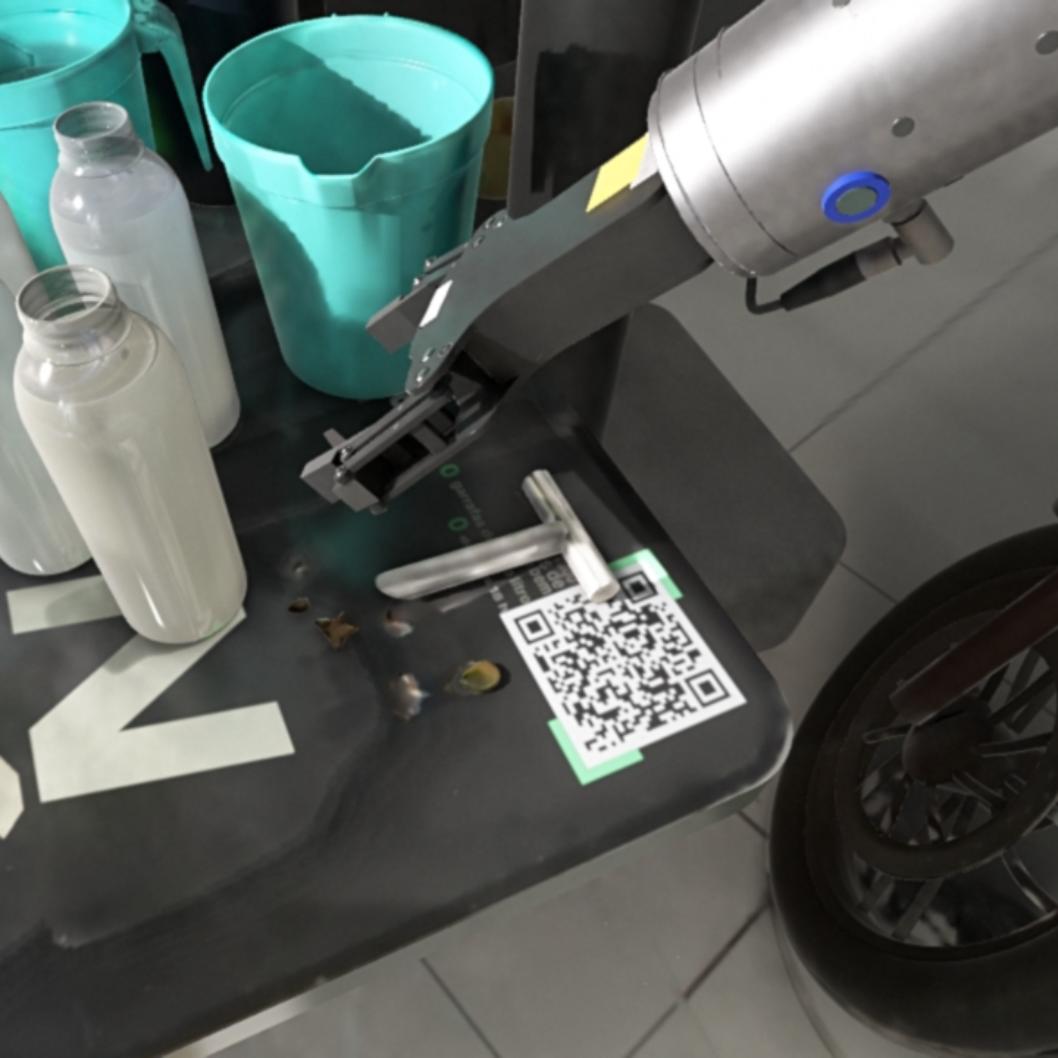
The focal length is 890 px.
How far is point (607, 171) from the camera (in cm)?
24.8
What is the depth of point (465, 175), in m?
0.472
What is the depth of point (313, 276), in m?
0.494
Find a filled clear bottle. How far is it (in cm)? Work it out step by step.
Pixel: (99, 437)
Opposite edges: (57, 488), (199, 417)
Size in the image = √((199 - 57)² + (488 - 417)²) = 159 px
Real size ≈ 6.6 cm
Depth = focal length × real size / size in the image = 890 × 6.6 / 159 = 36.9 cm
